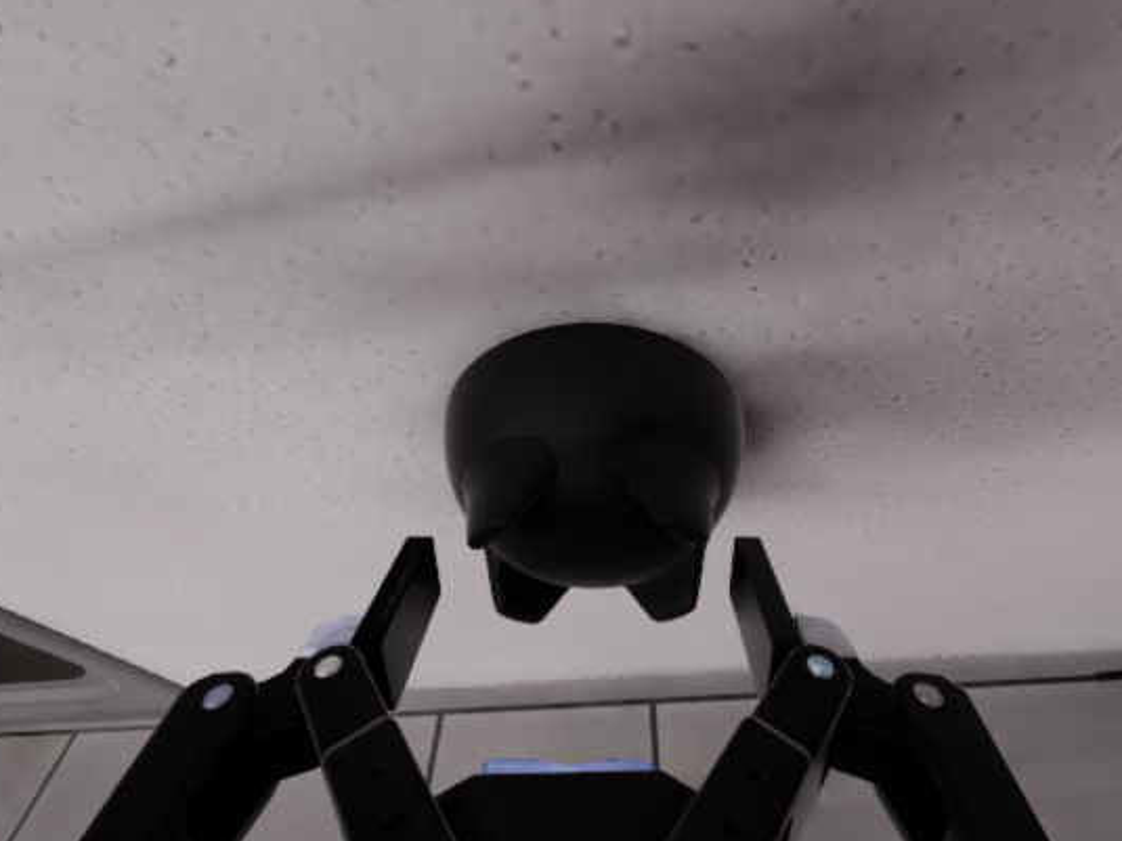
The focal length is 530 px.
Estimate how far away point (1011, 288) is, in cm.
17.3
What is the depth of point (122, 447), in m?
0.230
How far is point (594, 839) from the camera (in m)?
0.081
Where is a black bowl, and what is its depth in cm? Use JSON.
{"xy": [540, 422], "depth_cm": 16.5}
